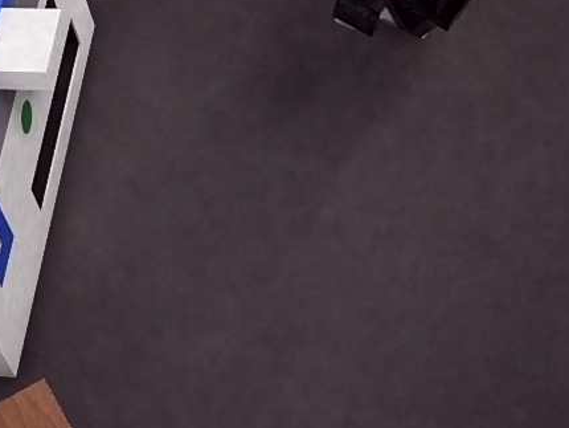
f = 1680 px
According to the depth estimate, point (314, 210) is 706 millimetres from the camera.
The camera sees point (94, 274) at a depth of 702 millimetres.
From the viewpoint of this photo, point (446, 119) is 722 millimetres away.
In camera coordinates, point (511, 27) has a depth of 744 millimetres.
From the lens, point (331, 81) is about 740 millimetres away.
